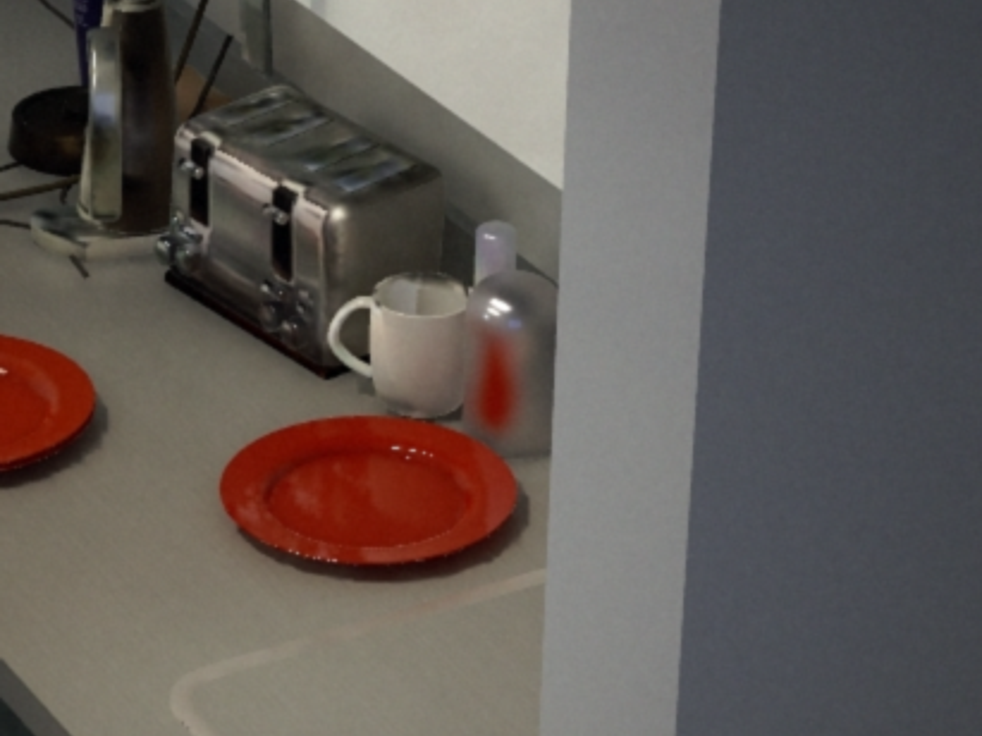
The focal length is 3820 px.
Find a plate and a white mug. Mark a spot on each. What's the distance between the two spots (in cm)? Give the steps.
Plate: at (412, 507), depth ≈ 337.9 cm
White mug: at (409, 373), depth ≈ 349.8 cm
Gap in the image plane ≈ 11.7 cm
Depth gap = 349.8 - 337.9 = 11.9 cm
Distance = √(gap in the image plane² + depth gap²) = √(11.7² + 11.9²) = 16.7 cm
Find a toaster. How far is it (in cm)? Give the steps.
Position in the image: (256, 221)
Opposite edges: (234, 324), (355, 121)
Apparent size = √((355 - 234)² + (324 - 121)²) = 236 px
Actual size ≈ 22.9 cm
Distance = focal length · actual size / apparent size = 3820 · 22.9 / 236 = 370.7 cm
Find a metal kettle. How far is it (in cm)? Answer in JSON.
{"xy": [115, 178], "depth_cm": 371.1}
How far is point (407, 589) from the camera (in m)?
3.266
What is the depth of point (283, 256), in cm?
359.1
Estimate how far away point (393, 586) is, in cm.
326.9
